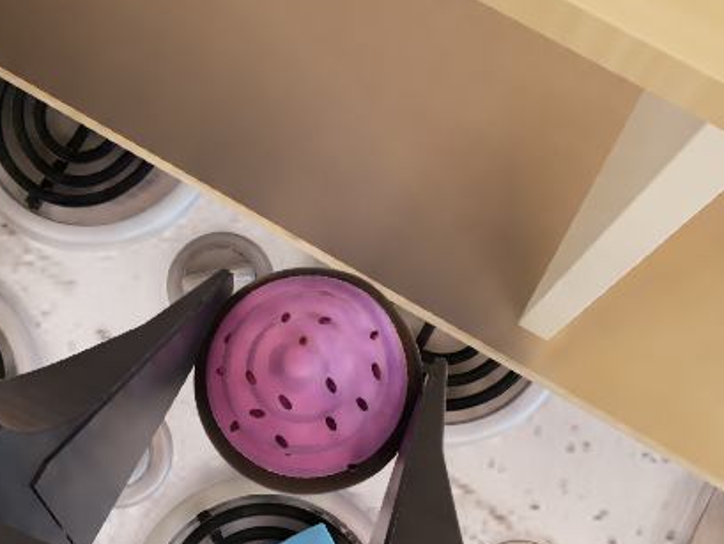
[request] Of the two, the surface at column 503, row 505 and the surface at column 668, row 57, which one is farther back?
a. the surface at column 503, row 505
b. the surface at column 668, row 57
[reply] a. the surface at column 503, row 505
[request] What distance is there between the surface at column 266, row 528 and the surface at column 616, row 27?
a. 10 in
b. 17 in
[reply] b. 17 in
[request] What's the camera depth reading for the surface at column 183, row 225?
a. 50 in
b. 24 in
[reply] b. 24 in
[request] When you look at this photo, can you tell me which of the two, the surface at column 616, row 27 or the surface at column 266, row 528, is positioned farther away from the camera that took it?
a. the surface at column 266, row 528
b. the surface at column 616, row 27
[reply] a. the surface at column 266, row 528
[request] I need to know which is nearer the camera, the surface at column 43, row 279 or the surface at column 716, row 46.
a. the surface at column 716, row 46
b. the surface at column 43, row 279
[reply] a. the surface at column 716, row 46
